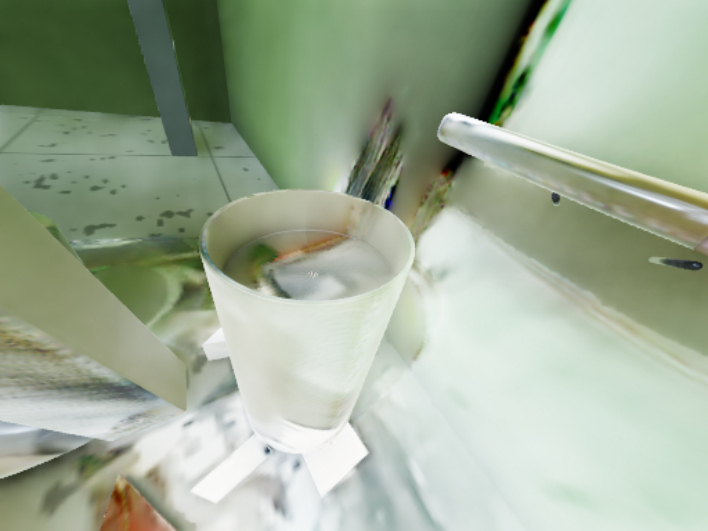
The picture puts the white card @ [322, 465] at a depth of 0.16 m.
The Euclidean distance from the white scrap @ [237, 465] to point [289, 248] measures 0.15 m.
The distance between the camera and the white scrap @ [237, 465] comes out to 0.15 m.
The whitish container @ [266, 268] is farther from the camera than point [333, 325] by 0.04 m.
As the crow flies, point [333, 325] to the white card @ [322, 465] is 0.14 m.
